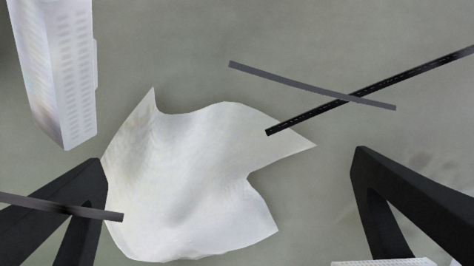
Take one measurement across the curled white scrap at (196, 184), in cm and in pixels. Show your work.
Real size ≈ 8.0 cm
Opposite edges: (108, 145), (273, 219)
Size in the image = √((273 − 108)² + (219 − 145)²) = 181 px
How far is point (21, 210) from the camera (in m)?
0.076
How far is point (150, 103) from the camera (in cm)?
12.5
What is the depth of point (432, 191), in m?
0.077
